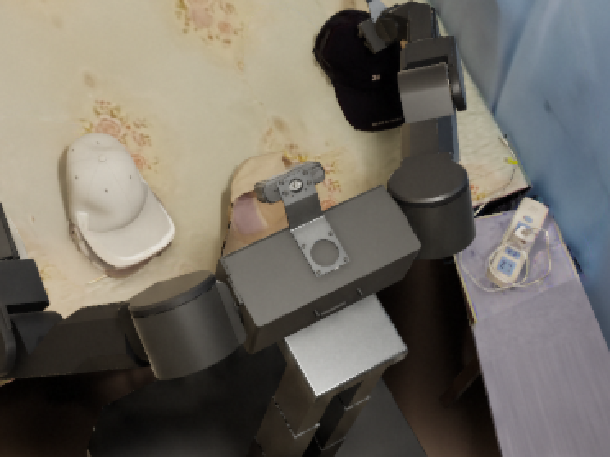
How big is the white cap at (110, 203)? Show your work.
True size ≈ 25.9 cm
Edges: (72, 143), (145, 258)
Size in the image = sqrt((145 - 72)^2 + (258 - 143)^2) = 136 px
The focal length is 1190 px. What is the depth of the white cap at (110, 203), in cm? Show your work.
Depth = focal length * true size / size in the image = 1190 * 25.9 / 136 = 226.6 cm
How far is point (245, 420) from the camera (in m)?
2.464
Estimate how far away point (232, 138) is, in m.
2.461
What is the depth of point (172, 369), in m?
1.542
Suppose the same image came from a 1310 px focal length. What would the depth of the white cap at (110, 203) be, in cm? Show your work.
Depth = focal length * true size / size in the image = 1310 * 25.9 / 136 = 249.5 cm
